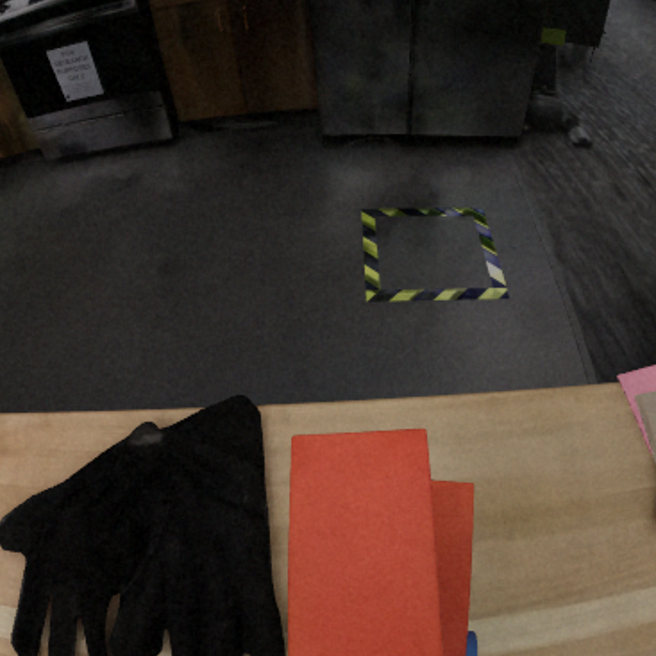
Of the surface at [494, 301] and the black glove at pixel [213, 583], the camera is closer to the black glove at pixel [213, 583].
Of the surface at [422, 217] and the surface at [347, 528], the one nearer the lens is the surface at [347, 528].
The camera is separated from the surface at [347, 378] by 1.52 m.
The camera depth at the surface at [553, 531] is 0.32 m.
In this image, the depth of the surface at [93, 360] is roughly 1.63 m.
In this image, the depth of the surface at [469, 315] is roughly 1.64 m.
